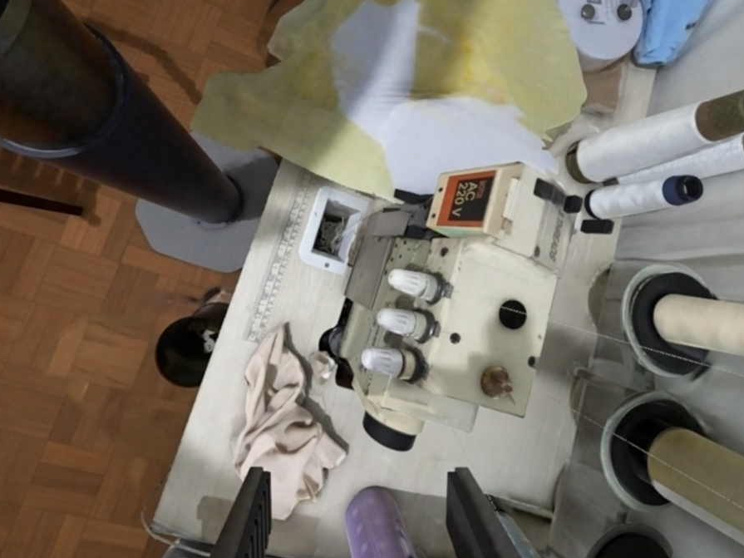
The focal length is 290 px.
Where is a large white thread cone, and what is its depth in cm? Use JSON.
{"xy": [588, 154], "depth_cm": 42.6}
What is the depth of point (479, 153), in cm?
32.8
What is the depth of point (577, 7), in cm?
43.6
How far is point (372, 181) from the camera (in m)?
0.31
